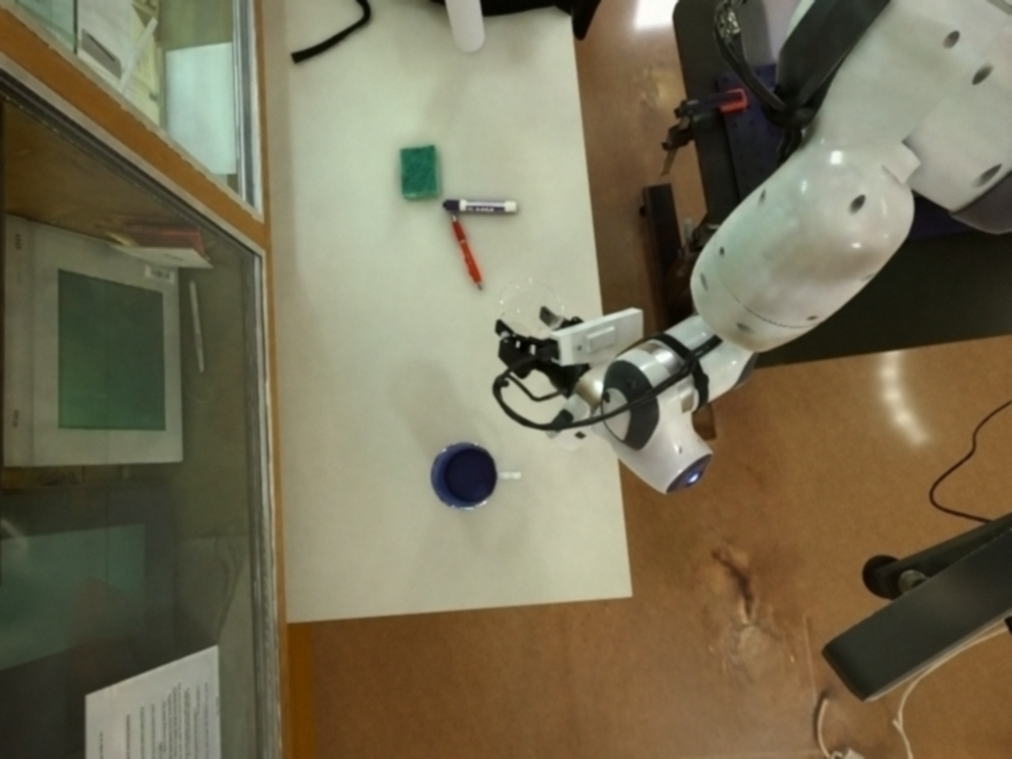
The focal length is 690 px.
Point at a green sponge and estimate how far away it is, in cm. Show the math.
Location: (413, 159)
Edge pixels: (417, 147), (420, 197)
Size in the image = √((420 − 417)² + (197 − 147)²) = 50 px
Real size ≈ 8.4 cm
Distance from the camera = focal length × real size / size in the image = 690 × 8.4 / 50 = 115.9 cm
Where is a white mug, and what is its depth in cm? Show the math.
Location: (462, 467)
Edge pixels: (449, 444), (489, 499)
Size in the image = √((489 − 449)² + (499 − 444)²) = 68 px
Real size ≈ 9.7 cm
Distance from the camera = focal length × real size / size in the image = 690 × 9.7 / 68 = 98.4 cm
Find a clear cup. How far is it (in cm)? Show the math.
Location: (533, 299)
Edge pixels: (500, 297), (563, 318)
Size in the image = √((563 − 500)² + (318 − 297)²) = 66 px
Real size ≈ 9.3 cm
Distance from the camera = focal length × real size / size in the image = 690 × 9.3 / 66 = 97.2 cm
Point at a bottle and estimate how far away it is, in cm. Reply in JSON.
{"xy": [468, 25], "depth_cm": 111.1}
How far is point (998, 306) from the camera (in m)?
1.000
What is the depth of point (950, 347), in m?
1.815
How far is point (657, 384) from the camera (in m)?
0.716
